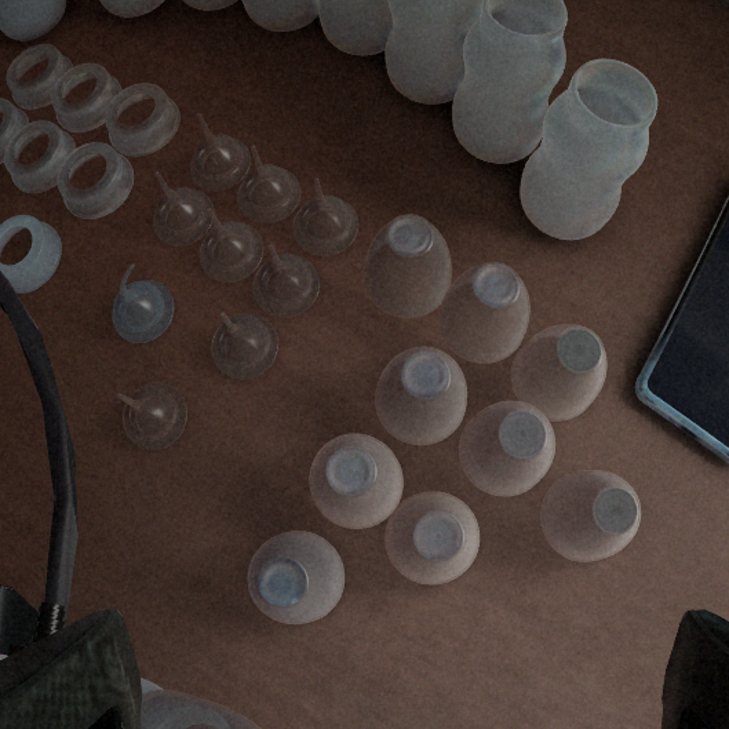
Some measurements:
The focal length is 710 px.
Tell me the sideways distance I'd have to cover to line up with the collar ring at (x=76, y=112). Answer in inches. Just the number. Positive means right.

-7.4

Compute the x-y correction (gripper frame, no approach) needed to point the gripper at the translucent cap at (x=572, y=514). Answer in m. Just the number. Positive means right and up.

(+0.077, -0.099)

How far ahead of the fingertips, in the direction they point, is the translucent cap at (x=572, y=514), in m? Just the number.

0.198

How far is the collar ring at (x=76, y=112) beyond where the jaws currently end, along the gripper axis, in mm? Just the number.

341

